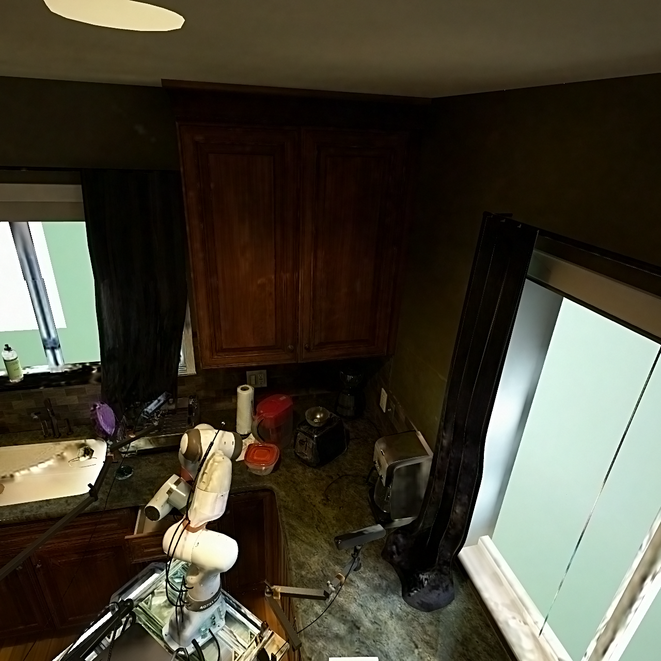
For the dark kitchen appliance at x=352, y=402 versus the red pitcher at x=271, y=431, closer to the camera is the red pitcher.
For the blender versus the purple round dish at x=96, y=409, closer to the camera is the purple round dish.
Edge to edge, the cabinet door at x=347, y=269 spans 45 centimeters.
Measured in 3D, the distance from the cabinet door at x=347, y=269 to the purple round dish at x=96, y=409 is 137 centimeters.
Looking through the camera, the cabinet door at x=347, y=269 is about 191 centimeters away.
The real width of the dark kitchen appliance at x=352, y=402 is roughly 16 centimeters.
